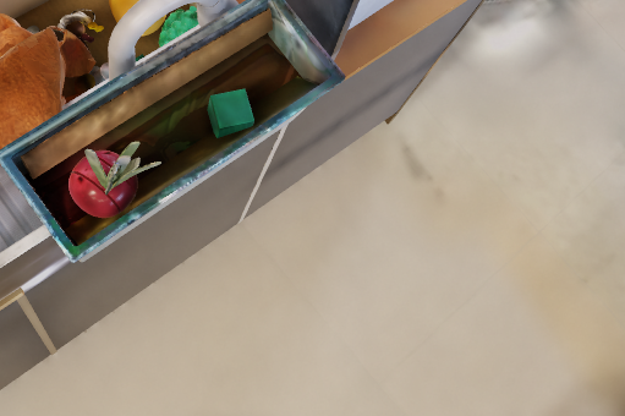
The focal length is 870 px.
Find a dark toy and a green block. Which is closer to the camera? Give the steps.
Dark toy: at (78, 17), depth ≈ 92.1 cm
Green block: at (232, 111), depth ≈ 69.2 cm
Comparison: 69.2 < 92.1
Closer: green block
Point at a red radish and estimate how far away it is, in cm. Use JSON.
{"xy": [92, 187], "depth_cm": 64.1}
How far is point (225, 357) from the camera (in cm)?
136.0
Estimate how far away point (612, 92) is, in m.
1.635
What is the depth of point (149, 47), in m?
0.967
